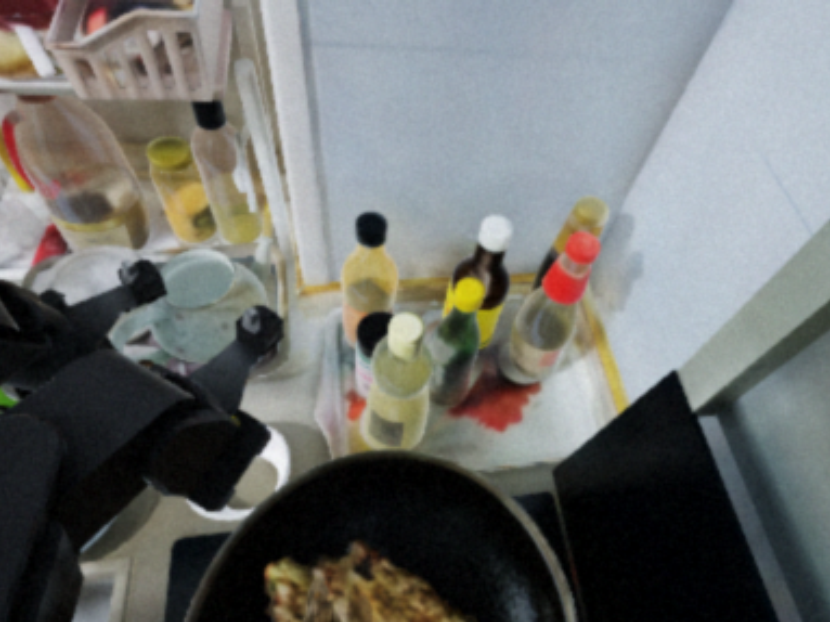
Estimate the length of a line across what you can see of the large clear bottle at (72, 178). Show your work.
True size ≈ 11.3 cm
Opposite edges: (41, 201), (118, 146)
Apparent size = √((118 - 41)² + (201 - 146)²) = 95 px
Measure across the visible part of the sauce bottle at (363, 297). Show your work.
True size ≈ 5.9 cm
Opposite edges: (342, 297), (393, 297)
Apparent size = 393 - 342 = 51 px
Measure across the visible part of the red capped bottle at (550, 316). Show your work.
True size ≈ 6.8 cm
Opposite edges: (523, 303), (574, 328)
Apparent size = √((574 - 523)² + (328 - 303)²) = 57 px
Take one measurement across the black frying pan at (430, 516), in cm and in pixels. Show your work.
True size ≈ 28.1 cm
Opposite edges: (229, 536), (543, 536)
Apparent size = 543 - 229 = 314 px
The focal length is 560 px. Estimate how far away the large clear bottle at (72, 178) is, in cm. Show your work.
Distance = focal length × true size / apparent size = 560 × 11.3 / 95 = 66.6 cm
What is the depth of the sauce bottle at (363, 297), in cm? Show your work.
Distance = focal length × true size / apparent size = 560 × 5.9 / 51 = 64.8 cm
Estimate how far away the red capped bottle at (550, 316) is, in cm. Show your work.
Distance = focal length × true size / apparent size = 560 × 6.8 / 57 = 66.8 cm
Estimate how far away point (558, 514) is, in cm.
68.8
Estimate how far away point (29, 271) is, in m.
0.72
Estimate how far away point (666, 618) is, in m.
0.51
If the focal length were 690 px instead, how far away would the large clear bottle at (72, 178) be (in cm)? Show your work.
Distance = focal length × true size / apparent size = 690 × 11.3 / 95 = 82.1 cm
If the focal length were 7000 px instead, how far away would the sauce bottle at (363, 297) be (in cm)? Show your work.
Distance = focal length × true size / apparent size = 7000 × 5.9 / 51 = 809.8 cm
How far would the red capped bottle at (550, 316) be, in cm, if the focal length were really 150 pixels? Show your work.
Distance = focal length × true size / apparent size = 150 × 6.8 / 57 = 17.9 cm
